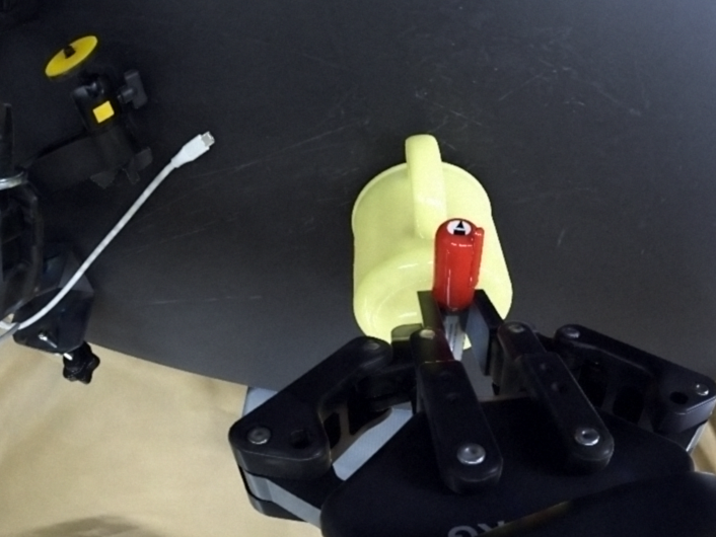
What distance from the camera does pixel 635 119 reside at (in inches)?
7.83

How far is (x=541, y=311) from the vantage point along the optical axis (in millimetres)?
334

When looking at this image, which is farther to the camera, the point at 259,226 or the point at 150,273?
the point at 150,273

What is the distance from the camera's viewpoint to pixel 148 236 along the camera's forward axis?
0.286 meters

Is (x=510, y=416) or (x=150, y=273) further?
(x=150, y=273)

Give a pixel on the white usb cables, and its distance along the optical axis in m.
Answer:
(195, 148), 0.226 m

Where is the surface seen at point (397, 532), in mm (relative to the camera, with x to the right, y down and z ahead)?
(6, 46, 58)

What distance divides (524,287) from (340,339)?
17.5cm

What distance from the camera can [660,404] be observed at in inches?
3.00

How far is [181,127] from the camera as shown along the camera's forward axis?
22.1 cm

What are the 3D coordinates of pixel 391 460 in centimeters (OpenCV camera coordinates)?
(0.7, 4.0, 7.6)

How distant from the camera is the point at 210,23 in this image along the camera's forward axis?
0.576 feet

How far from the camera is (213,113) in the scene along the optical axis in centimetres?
21.5

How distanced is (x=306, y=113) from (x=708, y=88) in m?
0.276

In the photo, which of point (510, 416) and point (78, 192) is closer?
point (510, 416)

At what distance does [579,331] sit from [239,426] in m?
0.106

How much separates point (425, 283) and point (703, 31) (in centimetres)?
24.6

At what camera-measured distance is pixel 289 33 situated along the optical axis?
0.181 metres
